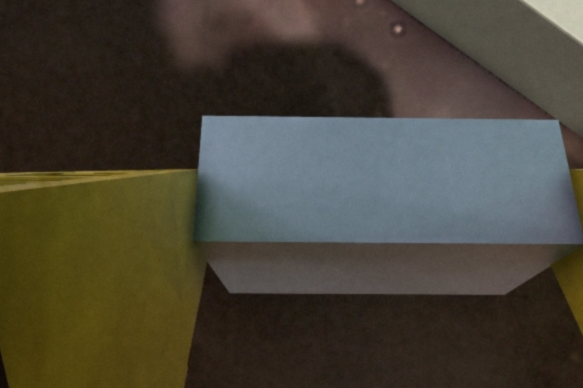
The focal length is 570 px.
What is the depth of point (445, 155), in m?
0.086
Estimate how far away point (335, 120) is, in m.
0.088
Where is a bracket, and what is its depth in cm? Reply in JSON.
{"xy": [300, 233], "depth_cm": 8.0}
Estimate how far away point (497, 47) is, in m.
0.150
